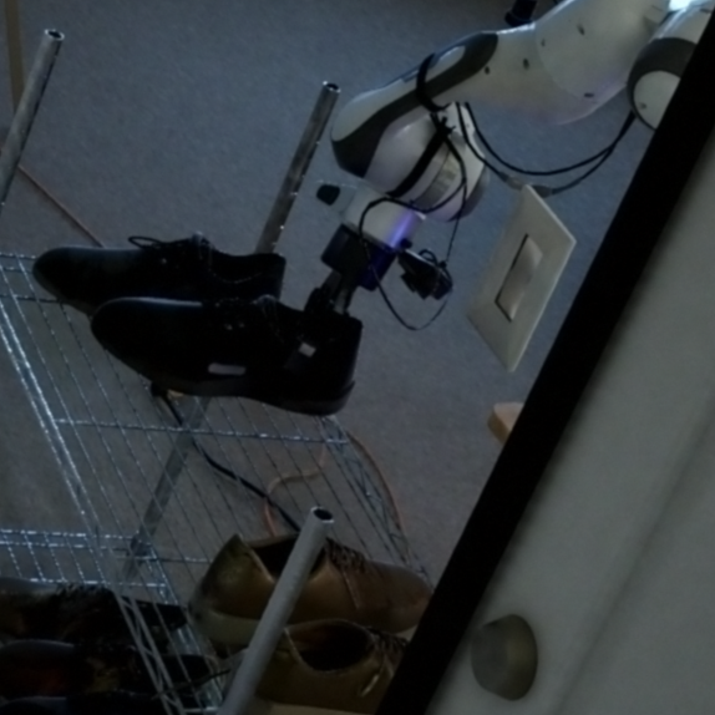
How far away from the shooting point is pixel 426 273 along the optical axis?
2770 millimetres

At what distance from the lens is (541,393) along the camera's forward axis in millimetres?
1740

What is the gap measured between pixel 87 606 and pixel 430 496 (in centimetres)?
109.2

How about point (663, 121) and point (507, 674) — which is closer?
point (663, 121)

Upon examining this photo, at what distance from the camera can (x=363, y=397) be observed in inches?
167.30

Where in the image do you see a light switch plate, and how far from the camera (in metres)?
(533, 247), 1.888 metres

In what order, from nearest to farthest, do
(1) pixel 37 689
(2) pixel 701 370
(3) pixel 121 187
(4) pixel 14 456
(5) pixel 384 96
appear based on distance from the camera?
(2) pixel 701 370, (5) pixel 384 96, (1) pixel 37 689, (4) pixel 14 456, (3) pixel 121 187

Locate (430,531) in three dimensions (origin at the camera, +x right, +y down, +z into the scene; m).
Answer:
(0.118, 0.281, 3.965)

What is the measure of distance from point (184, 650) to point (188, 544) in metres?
0.357

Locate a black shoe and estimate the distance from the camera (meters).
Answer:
(227, 351), 2.788 meters

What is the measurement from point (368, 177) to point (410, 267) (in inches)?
5.79

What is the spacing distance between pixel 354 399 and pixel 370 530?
1.280 feet

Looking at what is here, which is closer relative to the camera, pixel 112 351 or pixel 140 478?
pixel 112 351

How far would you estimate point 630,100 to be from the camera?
7.874 ft

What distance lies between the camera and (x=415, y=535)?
3939mm

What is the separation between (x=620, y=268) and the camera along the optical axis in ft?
5.484

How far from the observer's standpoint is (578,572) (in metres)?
1.721

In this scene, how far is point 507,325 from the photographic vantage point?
190.3cm

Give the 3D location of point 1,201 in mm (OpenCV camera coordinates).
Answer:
(-429, -189, 2948)
